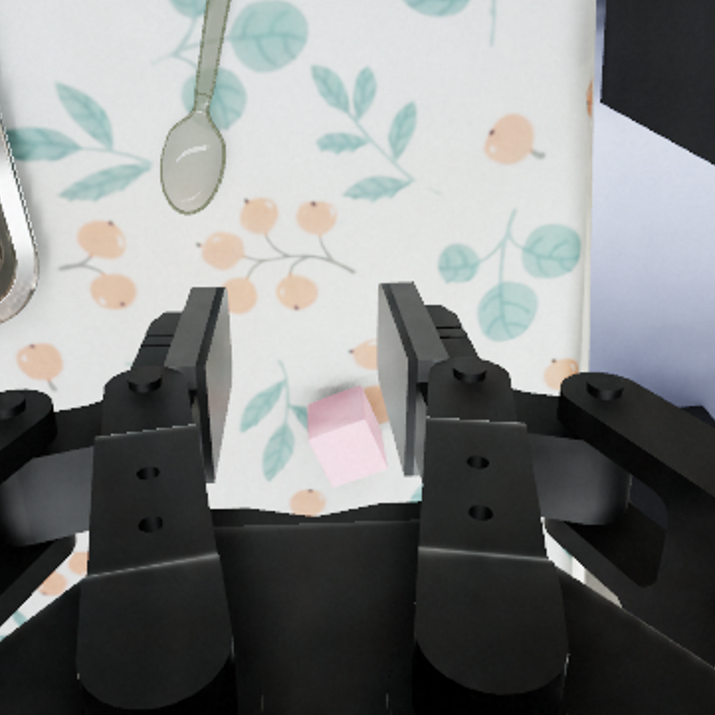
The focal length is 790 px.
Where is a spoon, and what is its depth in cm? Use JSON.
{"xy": [193, 167], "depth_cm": 39.0}
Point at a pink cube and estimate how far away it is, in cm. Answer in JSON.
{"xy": [343, 422], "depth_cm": 42.0}
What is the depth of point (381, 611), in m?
0.076
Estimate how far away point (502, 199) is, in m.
0.402
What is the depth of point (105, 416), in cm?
10.8
